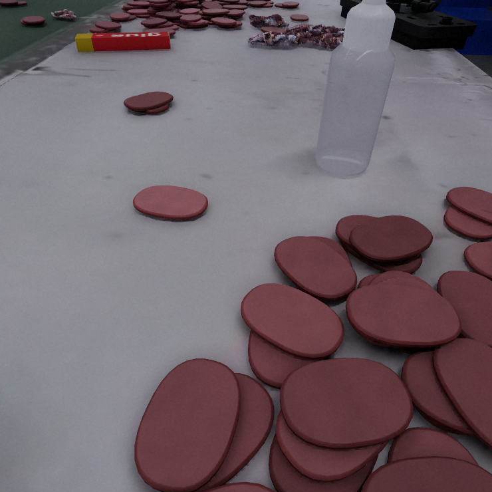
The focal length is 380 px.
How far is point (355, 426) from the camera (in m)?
0.09
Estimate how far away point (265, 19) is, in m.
0.45
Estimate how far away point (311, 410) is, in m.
0.10
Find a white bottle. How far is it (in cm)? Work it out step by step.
Position in the image: (368, 78)
Endpoints: (344, 175), (364, 49)
Span in pixels = √((364 - 344)² + (175 - 49)²) = 128 px
Real span ≈ 5.8 cm
Distance = focal length × real span / span in pixels = 380 × 5.8 / 128 = 17.2 cm
